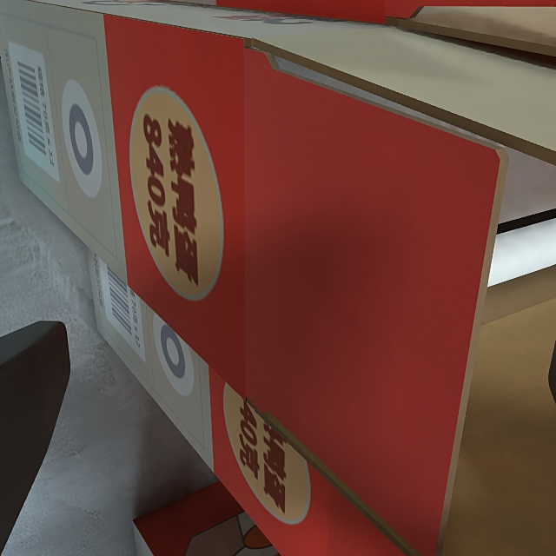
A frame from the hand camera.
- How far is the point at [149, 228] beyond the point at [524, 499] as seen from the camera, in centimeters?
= 5.9
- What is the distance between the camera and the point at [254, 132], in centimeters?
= 13.0
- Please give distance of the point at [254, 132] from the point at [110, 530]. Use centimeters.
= 39.0
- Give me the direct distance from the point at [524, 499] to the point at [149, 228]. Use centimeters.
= 12.1
